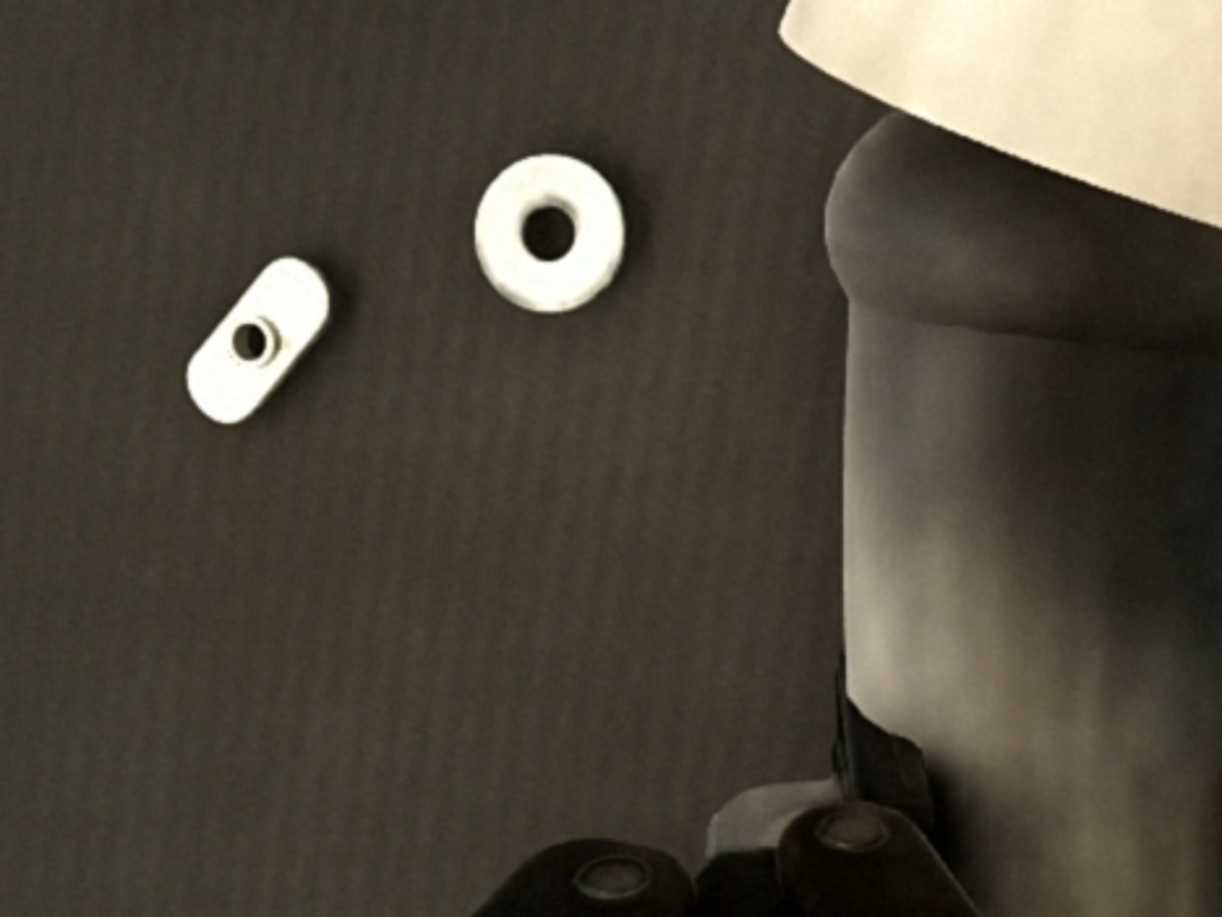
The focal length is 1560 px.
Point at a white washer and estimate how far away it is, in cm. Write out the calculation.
Pixel: (549, 296)
Endpoints: (550, 154), (550, 312)
Size in pixels = 312 − 154 = 158 px
Physical size ≈ 1.9 cm
Distance from the camera = focal length × physical size ÷ size in pixels = 1560 × 1.9 ÷ 158 = 18.8 cm
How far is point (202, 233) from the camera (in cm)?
20.5
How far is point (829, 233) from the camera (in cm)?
14.5
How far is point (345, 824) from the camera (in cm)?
20.7
